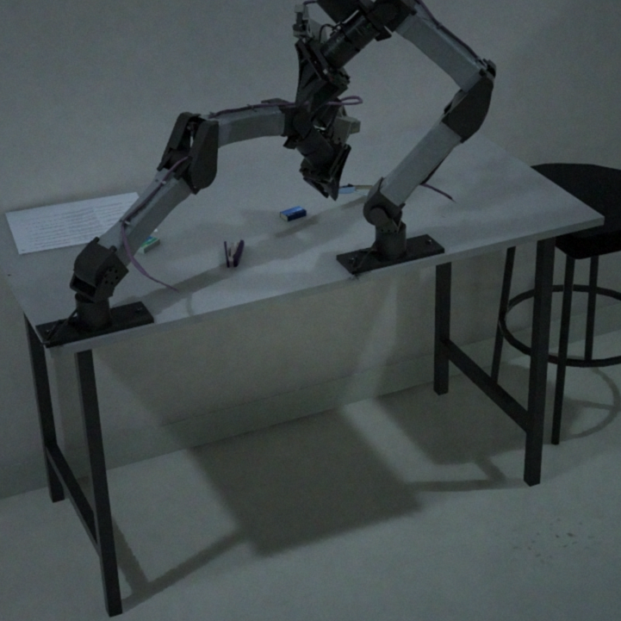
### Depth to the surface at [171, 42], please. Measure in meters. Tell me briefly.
Close to 3.13 m.

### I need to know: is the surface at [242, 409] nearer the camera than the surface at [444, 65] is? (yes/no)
no

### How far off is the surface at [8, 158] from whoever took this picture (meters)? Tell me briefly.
Roughly 3.09 m from the viewpoint.

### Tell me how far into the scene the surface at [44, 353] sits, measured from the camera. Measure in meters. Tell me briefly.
Close to 3.25 m.

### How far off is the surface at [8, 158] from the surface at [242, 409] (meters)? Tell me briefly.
roughly 0.94 m

